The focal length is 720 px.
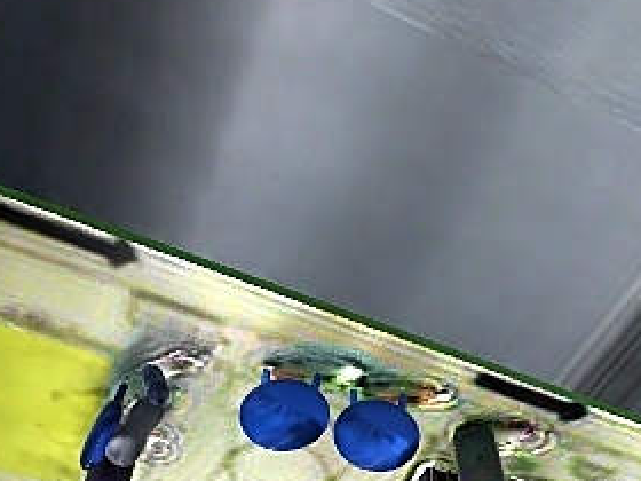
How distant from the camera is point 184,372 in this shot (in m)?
0.091

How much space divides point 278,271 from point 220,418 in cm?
5.9

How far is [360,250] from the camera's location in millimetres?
147

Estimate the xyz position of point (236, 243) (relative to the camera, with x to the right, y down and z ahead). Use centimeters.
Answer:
(-1.6, 0.1, 14.9)

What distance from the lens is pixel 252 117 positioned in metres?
0.134

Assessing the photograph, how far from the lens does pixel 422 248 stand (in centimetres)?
14.5

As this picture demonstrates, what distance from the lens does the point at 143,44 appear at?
0.129 m

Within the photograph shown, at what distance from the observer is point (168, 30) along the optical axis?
0.417ft

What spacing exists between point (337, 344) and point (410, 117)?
5.8cm

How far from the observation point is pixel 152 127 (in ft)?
0.450

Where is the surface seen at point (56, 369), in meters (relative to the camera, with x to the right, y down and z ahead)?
(-0.032, 0.016, 0.093)

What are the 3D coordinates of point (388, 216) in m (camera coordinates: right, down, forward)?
(0.014, -0.004, 0.142)

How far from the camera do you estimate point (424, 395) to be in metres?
0.090

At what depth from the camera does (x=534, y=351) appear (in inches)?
6.19
